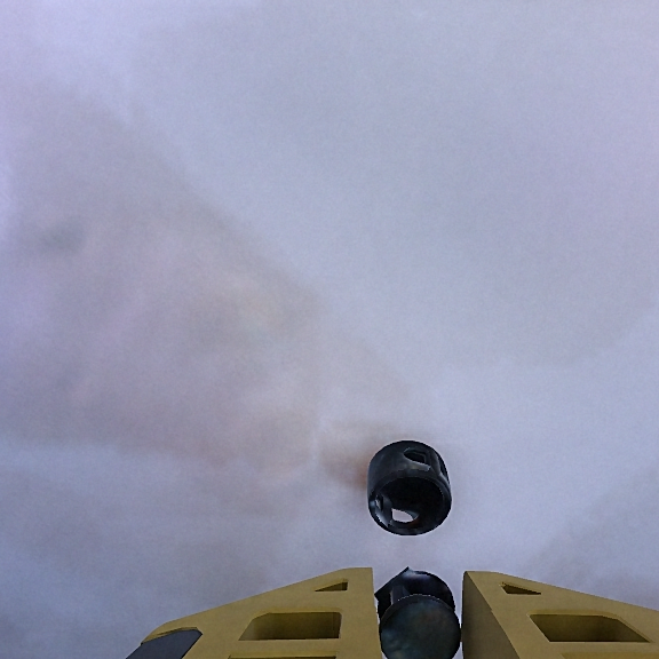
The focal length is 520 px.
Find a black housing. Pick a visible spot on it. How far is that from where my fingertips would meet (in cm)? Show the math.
Where the fingertips would meet: at (417, 610), depth ≈ 8.7 cm
Black housing: at (428, 491), depth ≈ 11.0 cm
Forward = object depth − fingertip depth = 11.0 − 8.7 = 2.3 cm
Right of the fingertips ≈ 0.5 cm
Down from the fingertips ≈ -1.3 cm
Total distance = √(forward² + right² + down²) = √(2.3² + 0.5² + (-1.3)²) = 2.7 cm
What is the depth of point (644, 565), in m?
0.124
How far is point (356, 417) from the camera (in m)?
0.104
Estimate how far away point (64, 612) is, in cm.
12.6
